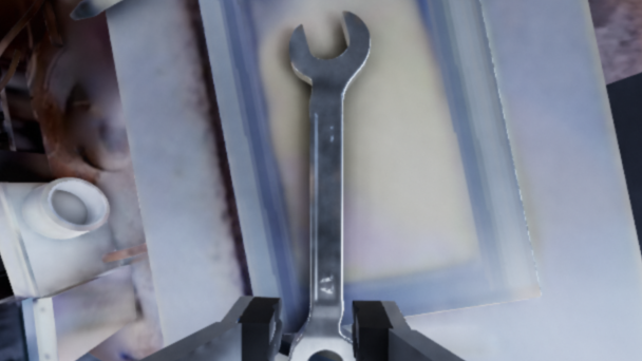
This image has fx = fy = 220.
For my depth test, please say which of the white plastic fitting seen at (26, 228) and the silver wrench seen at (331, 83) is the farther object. white plastic fitting
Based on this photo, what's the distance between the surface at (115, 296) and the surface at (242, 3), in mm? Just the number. 383
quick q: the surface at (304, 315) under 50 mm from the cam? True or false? False
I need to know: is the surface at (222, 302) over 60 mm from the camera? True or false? True
